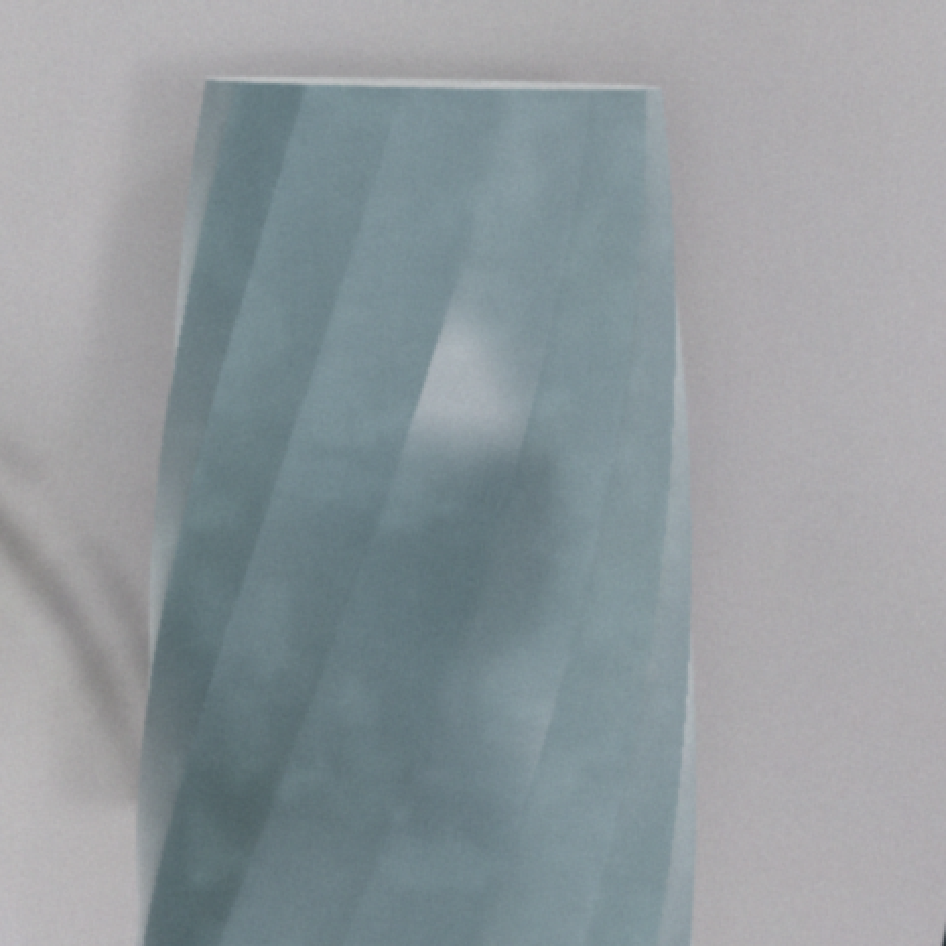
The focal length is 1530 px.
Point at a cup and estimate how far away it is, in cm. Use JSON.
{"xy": [366, 392], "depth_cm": 17.5}
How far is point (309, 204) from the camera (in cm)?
17.4
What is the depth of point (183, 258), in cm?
19.8
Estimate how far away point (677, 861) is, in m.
0.21
